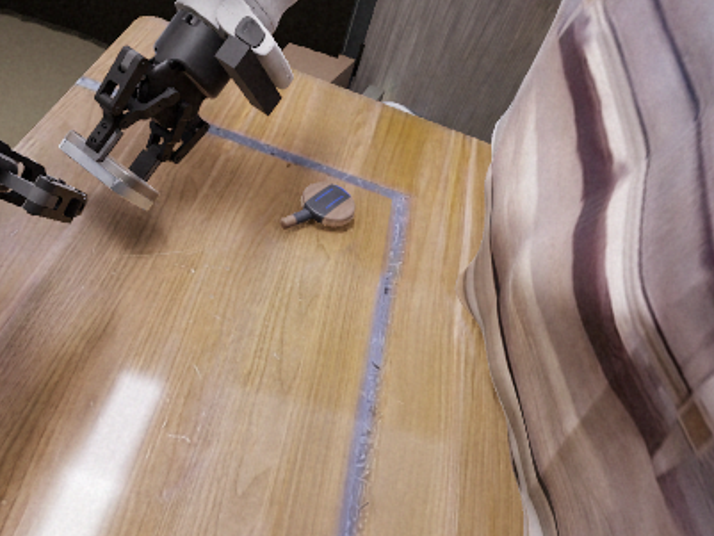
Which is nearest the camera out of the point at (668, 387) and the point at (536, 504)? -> the point at (668, 387)
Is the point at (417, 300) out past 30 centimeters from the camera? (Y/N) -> Y
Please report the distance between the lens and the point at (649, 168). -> about 50.6 centimeters
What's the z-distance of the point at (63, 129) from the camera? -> about 73.0 centimeters
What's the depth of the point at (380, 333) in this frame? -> about 65.8 centimeters
